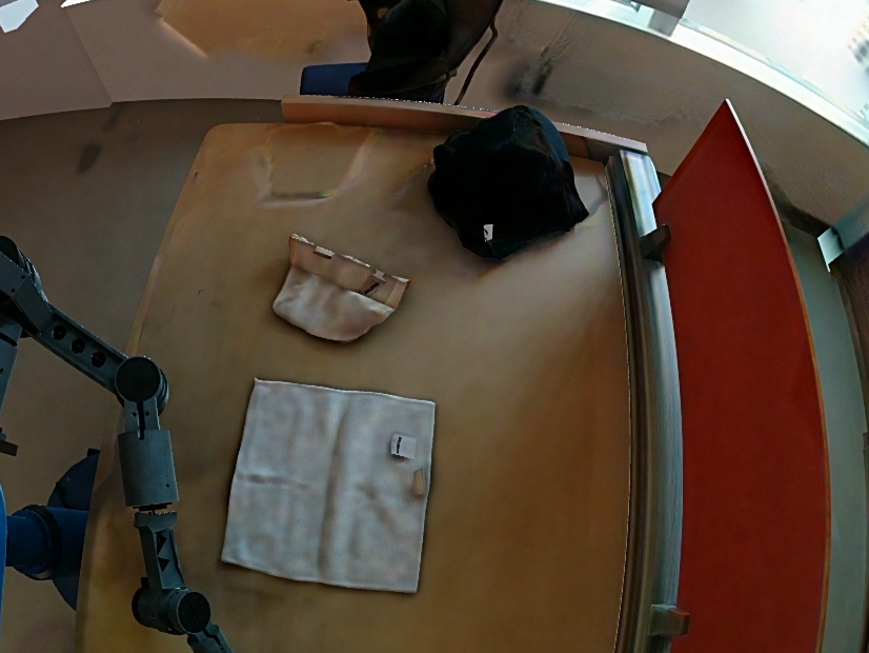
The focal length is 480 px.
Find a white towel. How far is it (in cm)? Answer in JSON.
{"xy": [346, 511], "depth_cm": 69.9}
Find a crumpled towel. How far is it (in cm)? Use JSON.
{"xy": [309, 301], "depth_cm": 80.6}
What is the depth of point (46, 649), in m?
1.22
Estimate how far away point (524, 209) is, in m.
0.82
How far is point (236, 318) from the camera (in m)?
0.82
